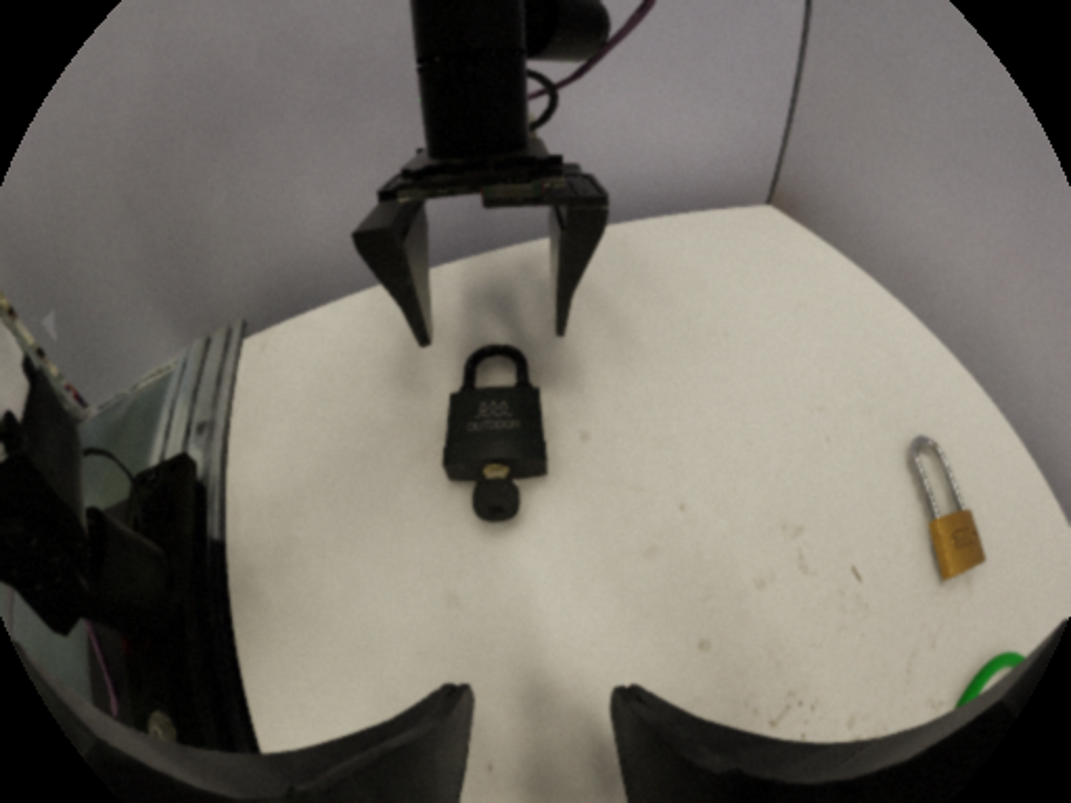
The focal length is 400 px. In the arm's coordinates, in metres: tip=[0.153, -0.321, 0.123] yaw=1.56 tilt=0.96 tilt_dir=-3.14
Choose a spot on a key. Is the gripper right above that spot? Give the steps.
Key: pixel (505, 490)
Spot straight below the gripper: (543, 675)
Offset right in the picture ~ -0.019 m
Offset up in the picture ~ 0.093 m
Picture right, in the arm's axes = (cos(yaw), sin(yaw)) = (cos(1.56), sin(1.56)) = (0.011, 1.000)
Picture up, in the arm's axes = (-sin(yaw), cos(yaw)) = (-1.000, 0.011)
Move = offset right * picture right + offset up * picture up = -0.019 * (0.011, 1.000) + 0.093 * (-1.000, 0.011) = (-0.093, -0.018) m
Target = tip + move = (0.153, -0.321) + (-0.093, -0.018) = (0.060, -0.339) m
Distance to move = sqrt((-0.093)**2 + (-0.018)**2) = 0.095 m
Lined up (within 0.02 m)? 0.095 >= 0.02, so no
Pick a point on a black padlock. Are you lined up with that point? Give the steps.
Black padlock: pixel (490, 425)
Spot straight below the gripper: (543, 675)
Offset right in the picture ~ -0.028 m
Offset up in the picture ~ 0.128 m
Picture right, in the arm's axes = (cos(yaw), sin(yaw)) = (cos(1.56), sin(1.56)) = (0.011, 1.000)
Picture up, in the arm's axes = (-sin(yaw), cos(yaw)) = (-1.000, 0.011)
Move = offset right * picture right + offset up * picture up = -0.028 * (0.011, 1.000) + 0.128 * (-1.000, 0.011) = (-0.128, -0.027) m
Target = tip + move = (0.153, -0.321) + (-0.128, -0.027) = (0.025, -0.348) m
Distance to move = sqrt((-0.128)**2 + (-0.027)**2) = 0.131 m
Lined up (within 0.02 m)? 0.131 >= 0.02, so no
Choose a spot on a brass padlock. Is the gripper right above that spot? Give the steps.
Brass padlock: pixel (961, 538)
Spot straight below the gripper: (543, 675)
Offset right in the picture ~ 0.294 m
Offset up in the picture ~ 0.021 m
Picture right, in the arm's axes = (cos(yaw), sin(yaw)) = (cos(1.56), sin(1.56)) = (0.011, 1.000)
Picture up, in the arm's axes = (-sin(yaw), cos(yaw)) = (-1.000, 0.011)
Move = offset right * picture right + offset up * picture up = 0.294 * (0.011, 1.000) + 0.021 * (-1.000, 0.011) = (-0.018, 0.294) m
Target = tip + move = (0.153, -0.321) + (-0.018, 0.294) = (0.135, -0.027) m
Distance to move = sqrt((-0.018)**2 + 0.294**2) = 0.295 m
Lined up (within 0.02 m)? 0.295 >= 0.02, so no
